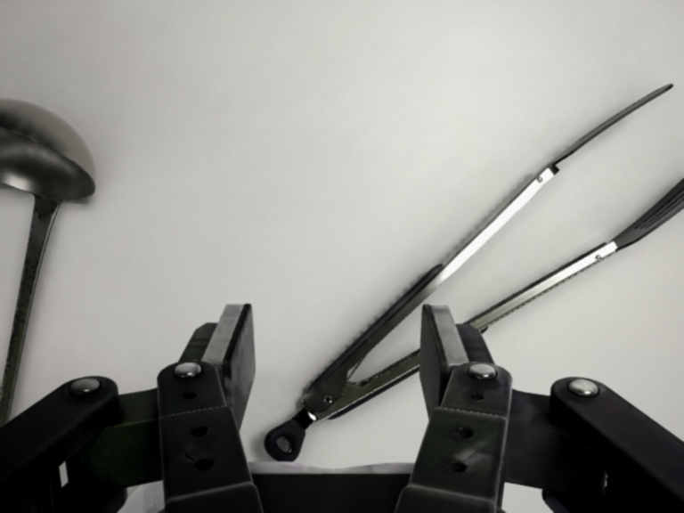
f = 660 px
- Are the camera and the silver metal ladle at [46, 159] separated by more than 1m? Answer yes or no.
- no
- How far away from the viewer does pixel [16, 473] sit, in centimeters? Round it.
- Depth: 10cm.
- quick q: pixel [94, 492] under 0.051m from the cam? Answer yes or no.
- no
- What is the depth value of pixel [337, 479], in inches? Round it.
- 4in from the camera.
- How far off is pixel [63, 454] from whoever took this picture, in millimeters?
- 112mm from the camera.
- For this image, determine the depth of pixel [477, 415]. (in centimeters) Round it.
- It's 11cm away.
